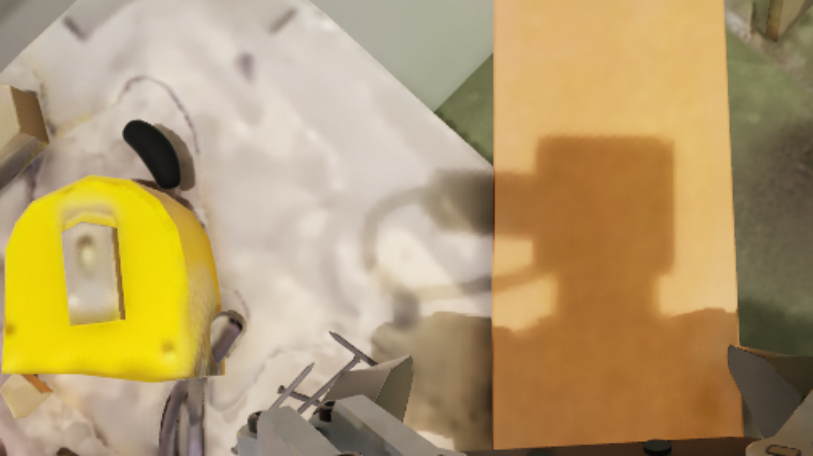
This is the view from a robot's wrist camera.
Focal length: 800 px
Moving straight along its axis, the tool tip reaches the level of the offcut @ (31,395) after 4.9 centimetres.
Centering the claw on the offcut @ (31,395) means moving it 18.9 centimetres left and 3.1 centimetres down.
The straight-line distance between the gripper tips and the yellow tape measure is 16.1 centimetres.
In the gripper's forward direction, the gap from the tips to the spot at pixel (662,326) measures 3.9 centimetres.
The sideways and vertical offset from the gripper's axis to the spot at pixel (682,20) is 4.4 centimetres right and 10.2 centimetres up.
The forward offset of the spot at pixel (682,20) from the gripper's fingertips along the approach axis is 7.2 centimetres.
